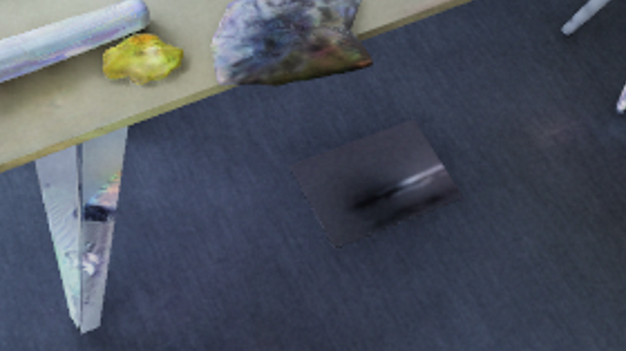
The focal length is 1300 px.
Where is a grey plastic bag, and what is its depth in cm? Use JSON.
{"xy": [323, 34], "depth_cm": 256.0}
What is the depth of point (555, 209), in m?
3.152
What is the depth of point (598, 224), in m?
3.124
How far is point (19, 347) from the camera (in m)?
2.966
